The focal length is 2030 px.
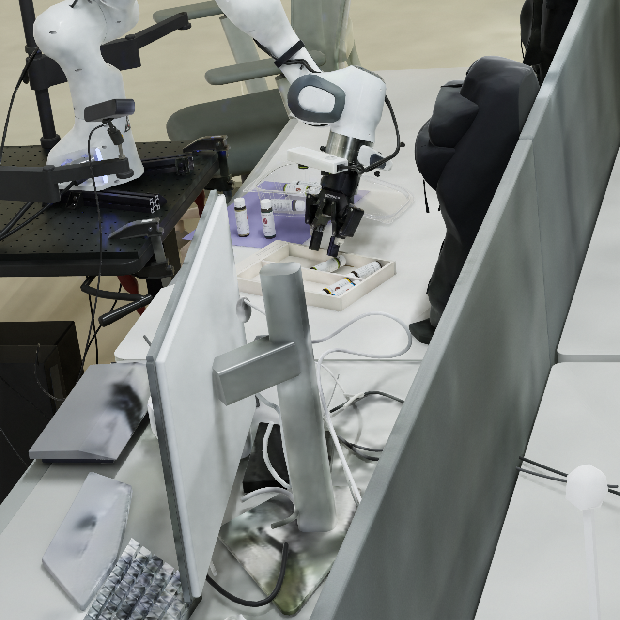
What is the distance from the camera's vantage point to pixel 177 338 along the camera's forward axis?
2.597 meters

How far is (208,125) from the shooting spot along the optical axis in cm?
563.2

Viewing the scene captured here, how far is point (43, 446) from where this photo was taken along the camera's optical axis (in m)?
3.236

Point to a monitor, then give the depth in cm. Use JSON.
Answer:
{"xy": [194, 366], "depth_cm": 270.3}

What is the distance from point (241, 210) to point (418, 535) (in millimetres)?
1725

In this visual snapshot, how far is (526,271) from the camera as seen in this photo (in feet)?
10.437

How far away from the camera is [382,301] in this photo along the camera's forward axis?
3.721m

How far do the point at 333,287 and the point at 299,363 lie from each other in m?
0.894

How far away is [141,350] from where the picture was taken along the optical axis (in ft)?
11.967

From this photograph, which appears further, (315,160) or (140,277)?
(140,277)

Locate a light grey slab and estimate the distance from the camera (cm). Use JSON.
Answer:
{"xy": [98, 551], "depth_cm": 298.9}

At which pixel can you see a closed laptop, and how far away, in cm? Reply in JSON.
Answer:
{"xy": [103, 409], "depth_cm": 332.4}

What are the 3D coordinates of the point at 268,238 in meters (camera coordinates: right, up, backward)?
(-0.084, 0.144, -4.056)

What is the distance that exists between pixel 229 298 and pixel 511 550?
0.559 m

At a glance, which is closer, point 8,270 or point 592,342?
point 592,342

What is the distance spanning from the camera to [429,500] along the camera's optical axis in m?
2.483

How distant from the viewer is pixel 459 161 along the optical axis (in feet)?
10.988

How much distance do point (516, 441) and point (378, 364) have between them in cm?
45.8

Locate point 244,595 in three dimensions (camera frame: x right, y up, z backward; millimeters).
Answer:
(-92, -401, -2853)

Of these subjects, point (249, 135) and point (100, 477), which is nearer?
point (100, 477)
